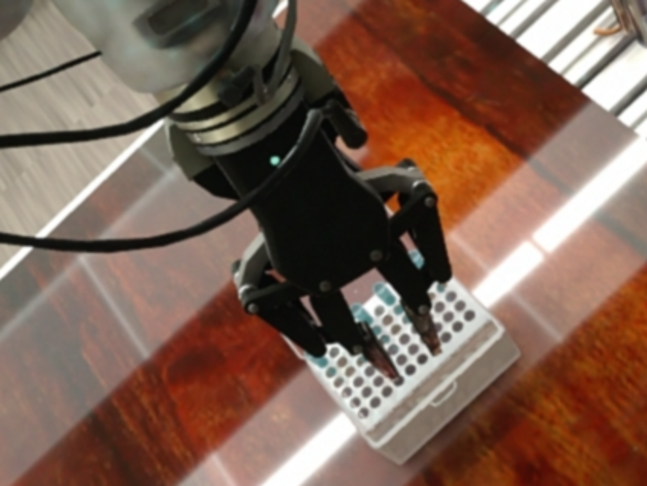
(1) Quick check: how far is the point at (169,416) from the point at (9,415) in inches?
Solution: 6.6 inches
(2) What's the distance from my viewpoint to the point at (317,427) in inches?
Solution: 33.9 inches
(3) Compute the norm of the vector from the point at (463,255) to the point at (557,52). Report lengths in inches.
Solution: 7.5 inches
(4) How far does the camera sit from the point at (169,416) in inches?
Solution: 36.5 inches
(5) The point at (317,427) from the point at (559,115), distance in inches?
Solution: 11.6 inches
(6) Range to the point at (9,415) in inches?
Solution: 39.6 inches
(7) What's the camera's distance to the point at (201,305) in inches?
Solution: 38.0 inches
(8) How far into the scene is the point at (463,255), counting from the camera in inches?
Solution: 34.3 inches
